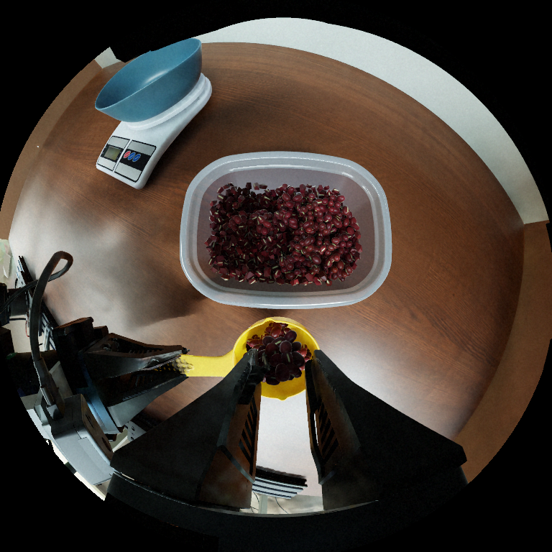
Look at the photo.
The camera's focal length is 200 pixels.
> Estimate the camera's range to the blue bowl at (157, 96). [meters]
0.128 meters
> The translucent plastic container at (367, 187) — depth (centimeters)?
13.7 centimeters
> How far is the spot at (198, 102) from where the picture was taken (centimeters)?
18.4 centimeters
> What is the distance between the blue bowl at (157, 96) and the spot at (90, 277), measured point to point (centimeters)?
27.2 centimeters
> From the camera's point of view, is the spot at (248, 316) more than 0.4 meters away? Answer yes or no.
no
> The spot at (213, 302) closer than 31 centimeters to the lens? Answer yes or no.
yes
